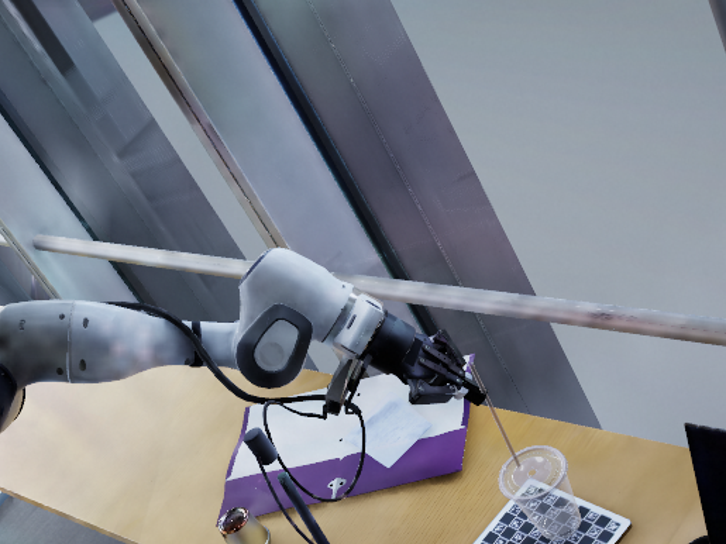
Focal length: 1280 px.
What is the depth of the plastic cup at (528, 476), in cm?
179.6
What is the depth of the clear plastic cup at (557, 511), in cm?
184.0
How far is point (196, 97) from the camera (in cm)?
208.1
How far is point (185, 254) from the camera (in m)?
2.653
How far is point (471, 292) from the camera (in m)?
2.091
